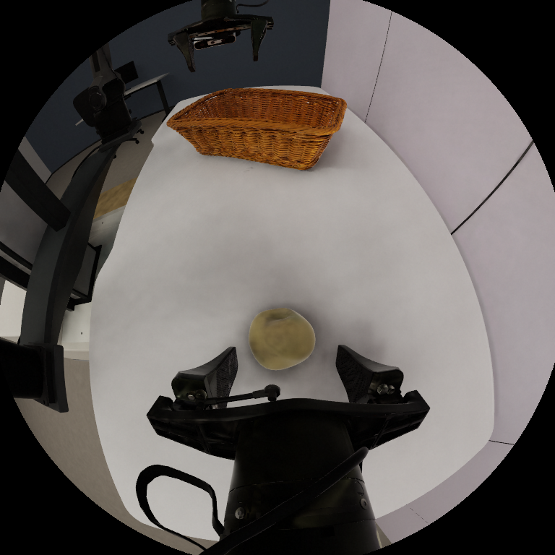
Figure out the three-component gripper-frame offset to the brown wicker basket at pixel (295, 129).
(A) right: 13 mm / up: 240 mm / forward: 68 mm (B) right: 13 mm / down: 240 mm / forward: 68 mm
A

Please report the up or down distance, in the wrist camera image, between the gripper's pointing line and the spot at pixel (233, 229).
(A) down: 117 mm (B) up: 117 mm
B

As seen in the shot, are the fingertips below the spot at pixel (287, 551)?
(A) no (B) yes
A

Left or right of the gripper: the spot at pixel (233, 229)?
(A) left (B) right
A

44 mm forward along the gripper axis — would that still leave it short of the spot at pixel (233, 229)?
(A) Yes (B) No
A

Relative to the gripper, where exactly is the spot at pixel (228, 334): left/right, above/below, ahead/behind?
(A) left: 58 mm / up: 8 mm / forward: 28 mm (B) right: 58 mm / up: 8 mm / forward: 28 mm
A

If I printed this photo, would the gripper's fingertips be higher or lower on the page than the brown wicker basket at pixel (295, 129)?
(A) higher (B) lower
B

